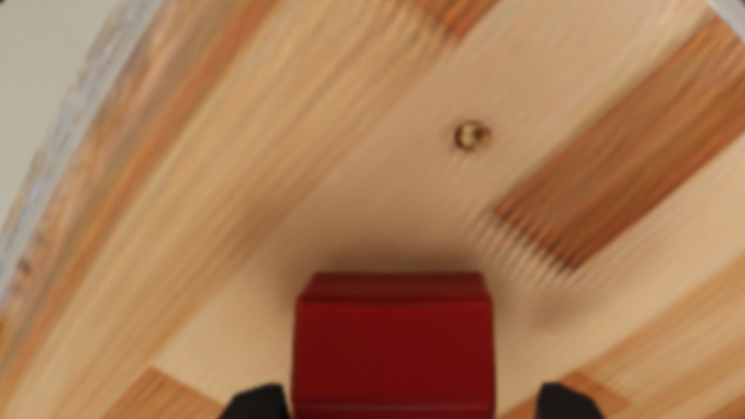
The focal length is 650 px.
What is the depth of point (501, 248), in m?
0.15
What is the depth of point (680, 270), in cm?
15.2
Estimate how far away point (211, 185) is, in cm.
13.7
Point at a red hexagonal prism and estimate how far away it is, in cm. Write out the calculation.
Location: (366, 330)
Opposite edges: (292, 365), (495, 365)
Size in the image = 495 - 292 = 203 px
Real size ≈ 4.0 cm
Depth = focal length * real size / size in the image = 650 * 4.0 / 203 = 12.8 cm
